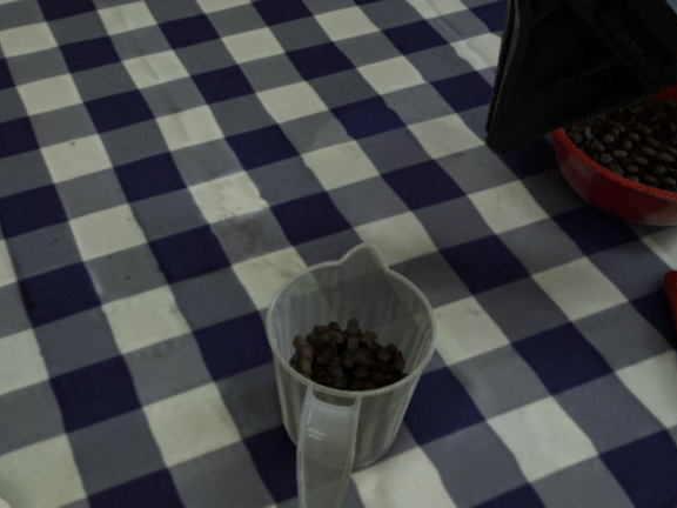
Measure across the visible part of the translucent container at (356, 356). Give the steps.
True span ≈ 10.8 cm
Edges: (338, 259), (376, 460)
Span in pixels = √((376 − 338)² + (460 − 259)²) = 205 px
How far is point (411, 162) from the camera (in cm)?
64.3
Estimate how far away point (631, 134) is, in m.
0.635
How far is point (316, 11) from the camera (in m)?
0.774
